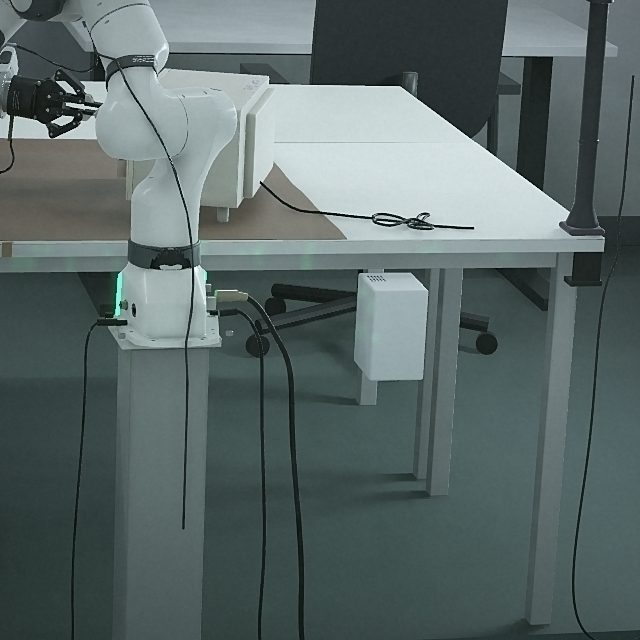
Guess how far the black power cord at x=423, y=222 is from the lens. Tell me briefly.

Looks like 4.49 m.

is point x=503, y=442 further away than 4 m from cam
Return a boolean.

true

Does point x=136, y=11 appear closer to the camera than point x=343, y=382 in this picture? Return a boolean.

true

